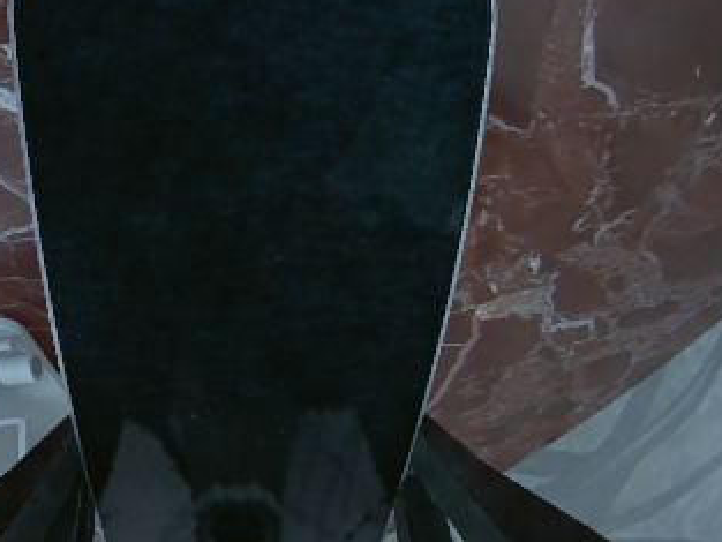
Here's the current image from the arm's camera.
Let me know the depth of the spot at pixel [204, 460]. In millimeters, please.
114 mm
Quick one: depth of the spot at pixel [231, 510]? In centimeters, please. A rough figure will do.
12 cm
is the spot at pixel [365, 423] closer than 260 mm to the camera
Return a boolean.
true
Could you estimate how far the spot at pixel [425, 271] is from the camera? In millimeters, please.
100 mm
